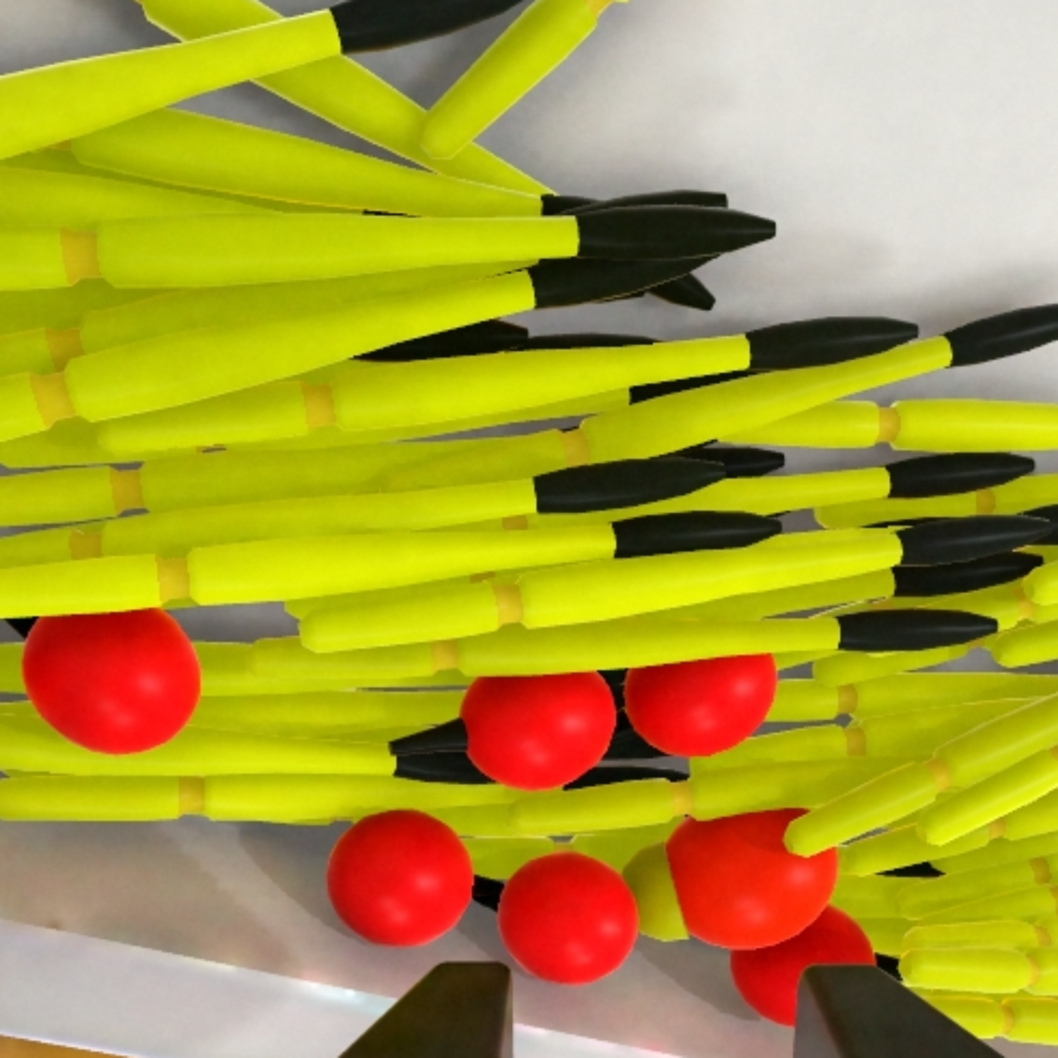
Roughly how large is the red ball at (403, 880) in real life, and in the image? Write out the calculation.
Physical size ≈ 1.1 cm
Edges: (351, 928), (456, 832)
Size in the image = sqrt((456 - 351)^2 + (928 - 832)^2) = 142 px
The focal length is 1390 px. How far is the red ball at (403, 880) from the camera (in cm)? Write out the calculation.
Distance = focal length * physical size / size in the image = 1390 * 1.1 / 142 = 10.8 cm
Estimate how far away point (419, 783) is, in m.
0.115
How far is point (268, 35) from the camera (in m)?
0.085
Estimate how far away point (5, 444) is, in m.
0.096
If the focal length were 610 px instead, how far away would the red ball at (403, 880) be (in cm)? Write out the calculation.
Distance = focal length * physical size / size in the image = 610 * 1.1 / 142 = 4.7 cm
